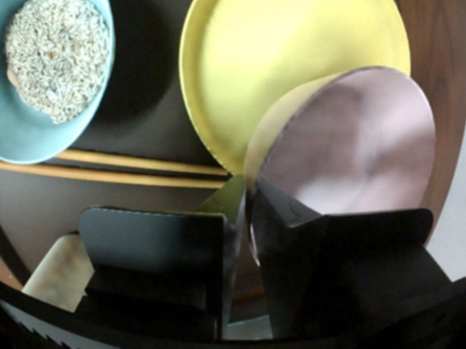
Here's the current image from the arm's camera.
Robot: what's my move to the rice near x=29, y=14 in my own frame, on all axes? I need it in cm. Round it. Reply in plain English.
You'd move 14 centimetres to the left, 10 centimetres up and 2 centimetres forward.
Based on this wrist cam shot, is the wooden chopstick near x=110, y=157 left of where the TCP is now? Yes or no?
yes
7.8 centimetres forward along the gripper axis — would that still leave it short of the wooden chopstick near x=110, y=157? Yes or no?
no
